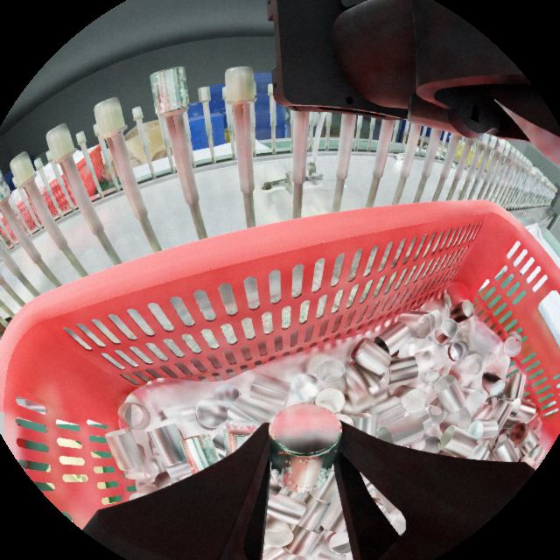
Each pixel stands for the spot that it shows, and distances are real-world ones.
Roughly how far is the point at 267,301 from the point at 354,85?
12.3 centimetres

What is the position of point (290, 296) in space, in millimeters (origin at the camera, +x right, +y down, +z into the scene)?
(7, 10, 135)

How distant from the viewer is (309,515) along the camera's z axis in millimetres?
106

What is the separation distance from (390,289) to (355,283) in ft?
0.173

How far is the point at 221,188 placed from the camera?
391 mm

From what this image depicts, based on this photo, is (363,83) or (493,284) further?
(493,284)

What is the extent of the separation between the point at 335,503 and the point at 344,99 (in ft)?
0.835

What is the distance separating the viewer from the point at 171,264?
0.307ft

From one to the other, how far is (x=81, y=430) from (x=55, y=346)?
75 millimetres

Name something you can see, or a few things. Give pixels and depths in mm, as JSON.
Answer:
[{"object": "peg", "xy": [68, 165], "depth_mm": 99}, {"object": "silver cap", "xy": [302, 454], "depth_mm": 52}, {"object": "red basket", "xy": [76, 395], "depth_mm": 105}]

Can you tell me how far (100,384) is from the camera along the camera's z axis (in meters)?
0.130

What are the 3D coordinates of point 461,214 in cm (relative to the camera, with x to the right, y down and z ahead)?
(16.1, -5.8, 14.2)

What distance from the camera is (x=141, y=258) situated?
96mm

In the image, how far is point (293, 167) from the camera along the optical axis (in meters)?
0.185

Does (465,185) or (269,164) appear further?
(269,164)

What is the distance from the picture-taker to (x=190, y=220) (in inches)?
12.58

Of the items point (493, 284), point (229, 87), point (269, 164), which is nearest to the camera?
point (229, 87)

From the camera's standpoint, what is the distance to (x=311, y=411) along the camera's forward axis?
0.070 m
